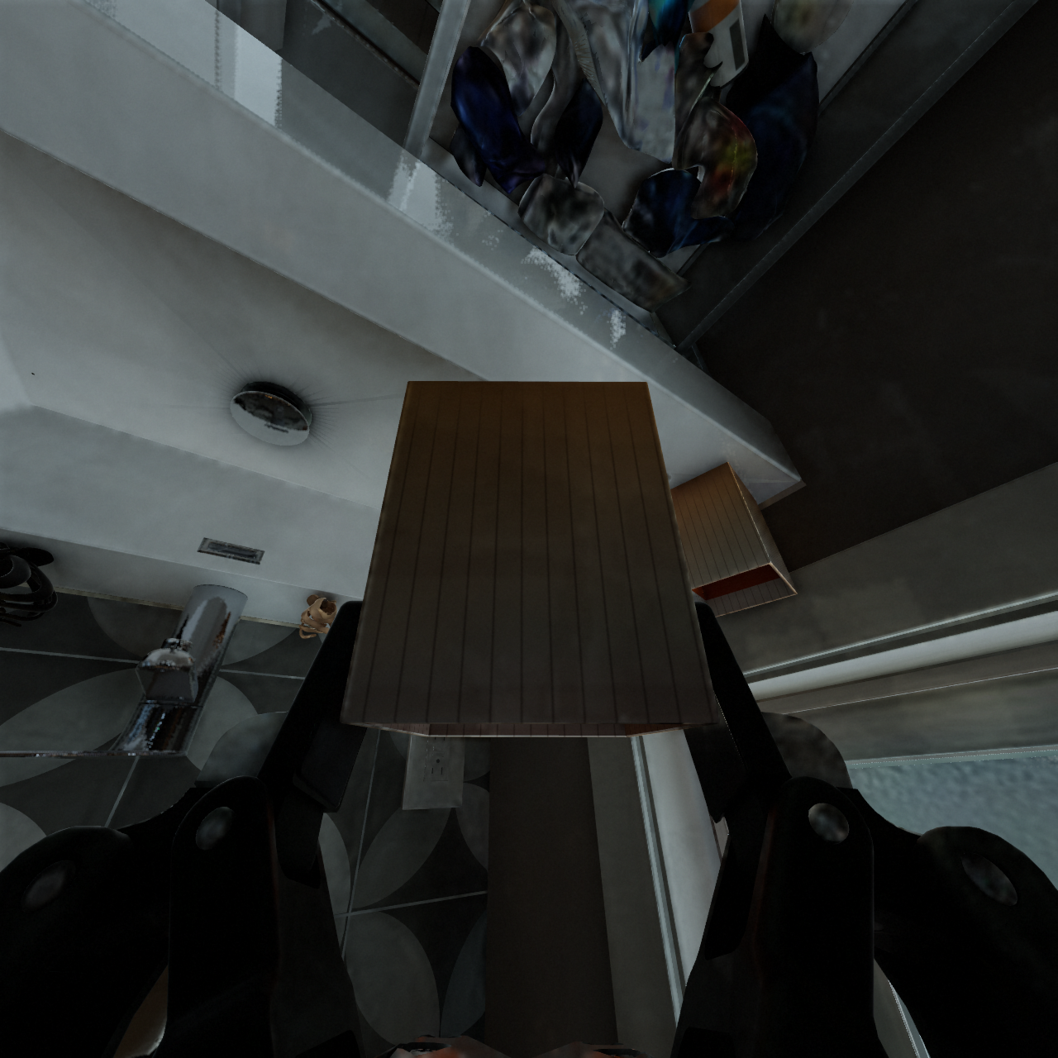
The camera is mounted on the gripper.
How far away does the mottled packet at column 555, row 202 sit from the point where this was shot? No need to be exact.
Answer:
33 cm
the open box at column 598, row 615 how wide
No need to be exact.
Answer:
7 cm
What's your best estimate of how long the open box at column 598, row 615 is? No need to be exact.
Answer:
11 cm
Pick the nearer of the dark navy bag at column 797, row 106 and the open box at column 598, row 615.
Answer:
the open box
